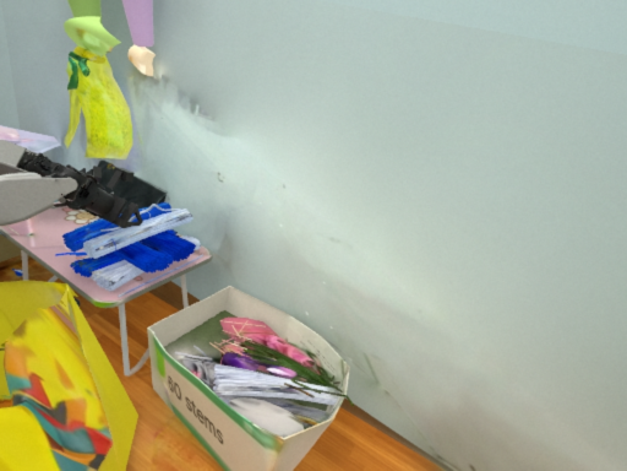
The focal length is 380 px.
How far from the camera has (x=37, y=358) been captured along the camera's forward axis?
84.4cm

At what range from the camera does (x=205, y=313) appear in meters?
1.236

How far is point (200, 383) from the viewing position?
0.925 meters

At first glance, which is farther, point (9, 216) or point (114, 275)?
point (114, 275)

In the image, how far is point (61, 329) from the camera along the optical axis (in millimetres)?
890

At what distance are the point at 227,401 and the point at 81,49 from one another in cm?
110.9

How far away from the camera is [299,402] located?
1035 millimetres

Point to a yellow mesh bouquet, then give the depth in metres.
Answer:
(113, 135), 1.292 metres

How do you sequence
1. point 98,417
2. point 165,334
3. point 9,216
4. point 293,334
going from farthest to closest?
point 293,334, point 165,334, point 98,417, point 9,216

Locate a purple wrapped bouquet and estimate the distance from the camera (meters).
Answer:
[138,21], 1.076 meters

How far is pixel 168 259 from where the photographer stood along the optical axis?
3.412 feet

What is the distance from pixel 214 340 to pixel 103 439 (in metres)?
0.383

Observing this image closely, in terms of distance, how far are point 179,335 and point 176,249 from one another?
28.5cm

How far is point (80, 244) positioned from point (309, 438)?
747mm

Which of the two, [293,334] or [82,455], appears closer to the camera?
[82,455]

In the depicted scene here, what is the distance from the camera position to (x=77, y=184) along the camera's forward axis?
2.721 feet

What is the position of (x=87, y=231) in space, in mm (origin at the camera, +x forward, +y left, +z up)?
(1001, 594, 11)

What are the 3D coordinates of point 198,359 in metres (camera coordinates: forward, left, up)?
(1.097, 0.330, -0.358)

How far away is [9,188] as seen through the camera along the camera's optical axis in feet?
2.418
